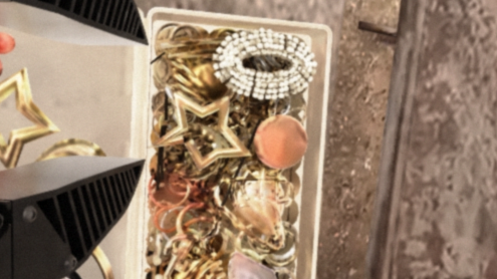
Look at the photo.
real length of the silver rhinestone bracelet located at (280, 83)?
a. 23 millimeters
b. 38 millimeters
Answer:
b
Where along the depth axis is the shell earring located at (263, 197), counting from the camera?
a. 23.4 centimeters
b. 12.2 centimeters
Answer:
a
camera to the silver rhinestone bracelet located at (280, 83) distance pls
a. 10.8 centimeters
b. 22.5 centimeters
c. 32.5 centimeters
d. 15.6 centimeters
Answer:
b
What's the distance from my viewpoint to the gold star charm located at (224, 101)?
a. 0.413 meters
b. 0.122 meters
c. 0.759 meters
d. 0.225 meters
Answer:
d
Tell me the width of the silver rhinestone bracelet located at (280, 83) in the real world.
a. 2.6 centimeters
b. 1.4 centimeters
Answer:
a
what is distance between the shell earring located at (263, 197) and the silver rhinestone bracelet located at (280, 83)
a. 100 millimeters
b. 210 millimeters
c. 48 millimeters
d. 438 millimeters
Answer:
c
